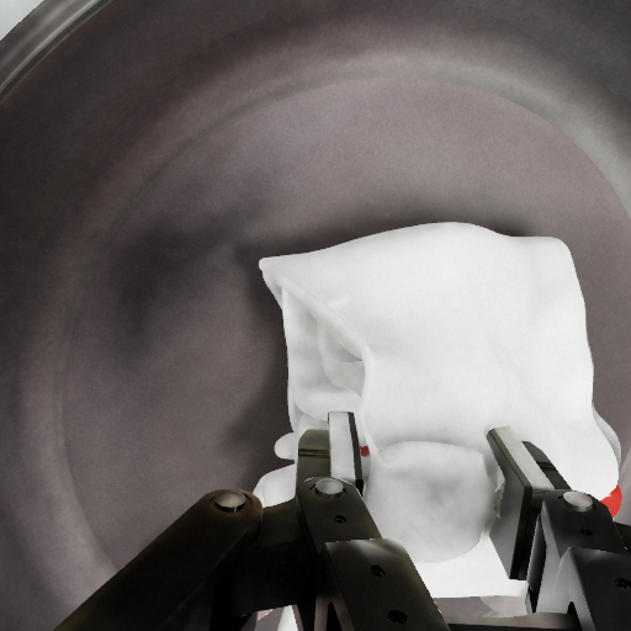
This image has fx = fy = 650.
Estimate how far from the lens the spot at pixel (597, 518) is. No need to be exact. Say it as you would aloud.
Twelve centimetres.
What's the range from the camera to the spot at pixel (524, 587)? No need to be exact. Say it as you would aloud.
Twenty-two centimetres.
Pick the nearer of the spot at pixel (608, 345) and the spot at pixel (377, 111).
The spot at pixel (377, 111).
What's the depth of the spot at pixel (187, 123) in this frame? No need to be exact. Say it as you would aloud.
Nineteen centimetres.
